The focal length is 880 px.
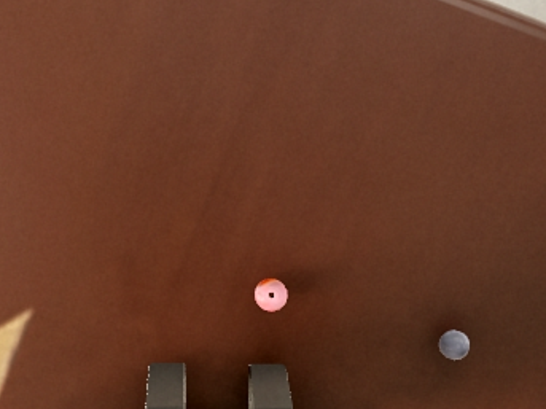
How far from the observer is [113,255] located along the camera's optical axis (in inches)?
7.14

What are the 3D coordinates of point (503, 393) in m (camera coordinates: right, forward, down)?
(0.050, 0.200, 0.041)

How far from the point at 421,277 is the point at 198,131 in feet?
0.186

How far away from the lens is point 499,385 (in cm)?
19.9

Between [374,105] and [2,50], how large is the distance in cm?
7.3

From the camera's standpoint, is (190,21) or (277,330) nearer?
(190,21)

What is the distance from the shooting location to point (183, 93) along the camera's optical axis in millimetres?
171

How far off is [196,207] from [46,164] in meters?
0.031

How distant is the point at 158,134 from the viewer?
17.3 cm

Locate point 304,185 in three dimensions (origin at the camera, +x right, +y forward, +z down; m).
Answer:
(0.006, 0.179, -0.004)

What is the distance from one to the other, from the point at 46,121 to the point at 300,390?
80 millimetres

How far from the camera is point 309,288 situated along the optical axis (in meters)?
0.188

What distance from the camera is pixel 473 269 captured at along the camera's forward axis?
0.620 feet

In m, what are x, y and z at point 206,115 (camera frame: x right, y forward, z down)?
(-0.013, 0.173, -0.018)

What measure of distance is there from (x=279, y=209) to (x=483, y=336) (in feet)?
0.175

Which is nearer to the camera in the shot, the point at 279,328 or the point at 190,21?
the point at 190,21

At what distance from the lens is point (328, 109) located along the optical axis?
0.572 feet

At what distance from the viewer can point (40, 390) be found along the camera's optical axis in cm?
19.1

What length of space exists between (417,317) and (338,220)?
29mm

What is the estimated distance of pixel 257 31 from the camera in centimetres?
16.8
